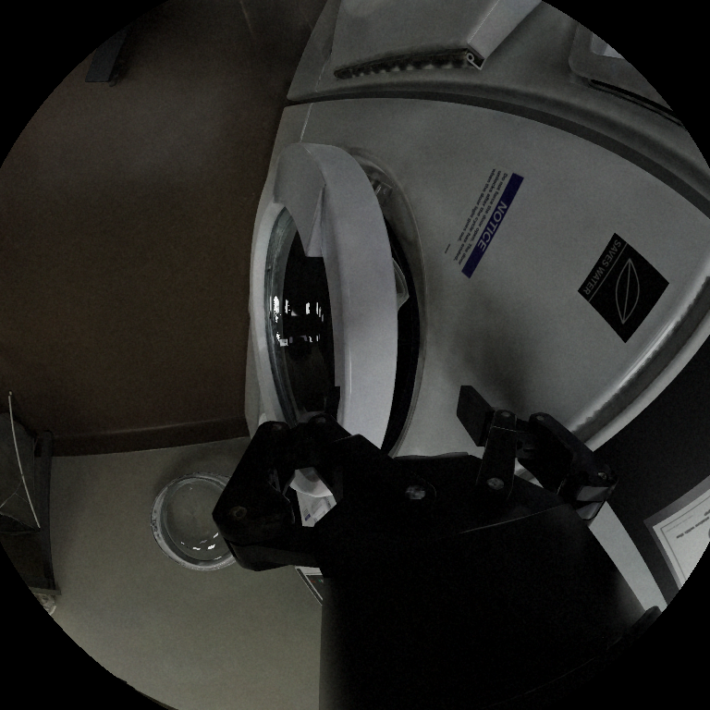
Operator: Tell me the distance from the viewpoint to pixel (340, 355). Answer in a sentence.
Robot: The z-distance from the camera to pixel (340, 355) is 7.7 in.
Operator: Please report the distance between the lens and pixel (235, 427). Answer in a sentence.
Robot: As far as I can tell, pixel (235, 427) is 56.8 in from the camera.
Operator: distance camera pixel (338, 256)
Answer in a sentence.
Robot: The depth at pixel (338, 256) is 6.8 in.
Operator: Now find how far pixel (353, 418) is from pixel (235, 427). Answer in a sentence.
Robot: The actual distance between pixel (235, 427) and pixel (353, 418) is close to 57.6 in.
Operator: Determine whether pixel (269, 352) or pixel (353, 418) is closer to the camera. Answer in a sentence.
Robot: Of pixel (269, 352) and pixel (353, 418), the lower depth value goes to pixel (353, 418).
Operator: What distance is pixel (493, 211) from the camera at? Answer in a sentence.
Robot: The depth of pixel (493, 211) is 5.3 in.
